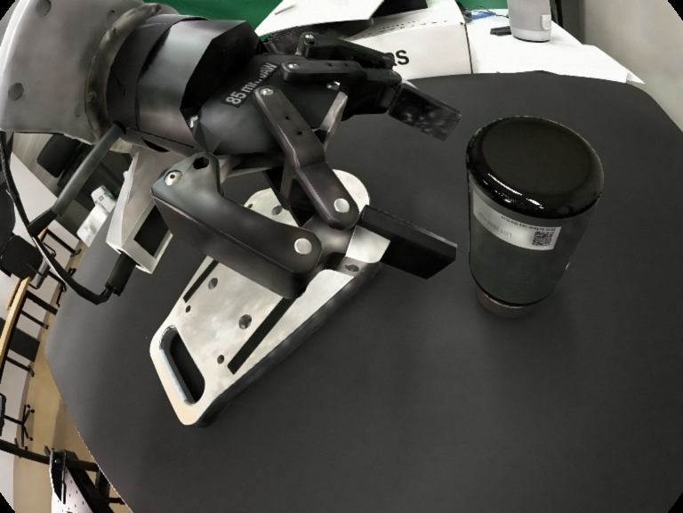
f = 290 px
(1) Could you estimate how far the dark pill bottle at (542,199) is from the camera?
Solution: 81 mm.
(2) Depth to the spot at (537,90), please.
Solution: 288 mm.
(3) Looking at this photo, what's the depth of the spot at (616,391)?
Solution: 108 mm.
